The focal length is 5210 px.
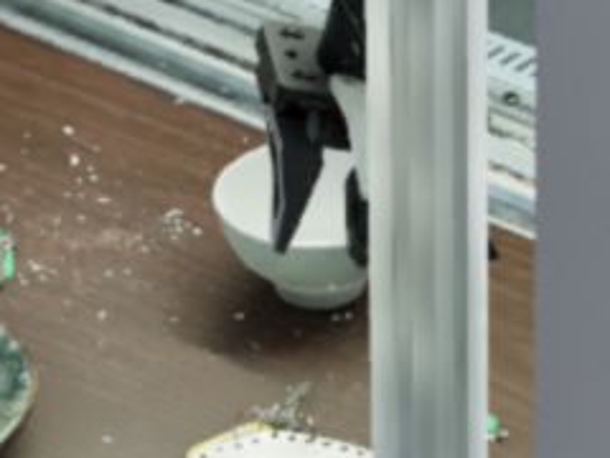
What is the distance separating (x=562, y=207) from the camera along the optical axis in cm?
170.3

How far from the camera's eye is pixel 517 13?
3.007 meters

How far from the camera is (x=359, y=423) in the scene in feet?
8.698

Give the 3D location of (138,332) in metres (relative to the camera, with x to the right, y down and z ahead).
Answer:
(-0.087, 0.054, 2.729)

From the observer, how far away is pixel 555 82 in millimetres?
1681

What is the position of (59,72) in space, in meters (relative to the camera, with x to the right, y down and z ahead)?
(-0.140, -0.089, 2.964)

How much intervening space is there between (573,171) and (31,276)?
1111 mm

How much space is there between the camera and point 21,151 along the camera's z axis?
2890mm

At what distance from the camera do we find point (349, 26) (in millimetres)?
2245

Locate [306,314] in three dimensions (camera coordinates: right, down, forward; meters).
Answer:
(0.001, 0.045, 2.740)

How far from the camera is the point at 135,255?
9.166 ft

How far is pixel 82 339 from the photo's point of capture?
2.724 meters

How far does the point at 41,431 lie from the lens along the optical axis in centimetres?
265.1
